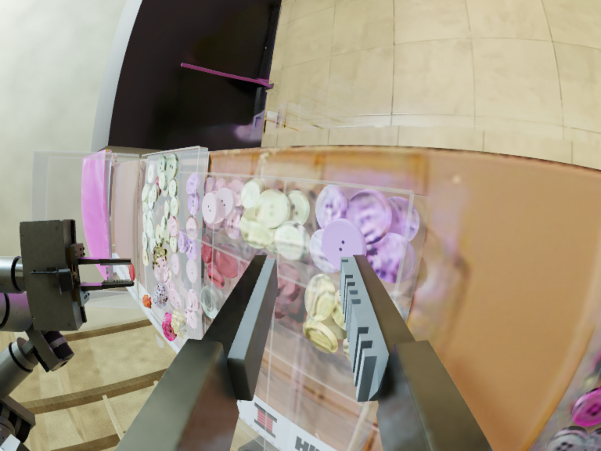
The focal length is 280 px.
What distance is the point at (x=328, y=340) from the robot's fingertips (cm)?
Around 7.4 centimetres.
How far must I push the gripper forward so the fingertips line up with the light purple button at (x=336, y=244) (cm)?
Around 4.6 centimetres.
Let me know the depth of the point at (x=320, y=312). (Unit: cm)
Around 14.1 centimetres.
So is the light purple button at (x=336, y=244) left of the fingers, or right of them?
Right.
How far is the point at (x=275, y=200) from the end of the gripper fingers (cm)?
Around 8.7 centimetres.
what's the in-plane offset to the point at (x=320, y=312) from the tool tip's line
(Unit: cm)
0.6 centimetres right and 4.6 centimetres down.
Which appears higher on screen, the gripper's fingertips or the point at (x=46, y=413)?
The gripper's fingertips.
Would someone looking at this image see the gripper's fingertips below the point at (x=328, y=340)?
No.
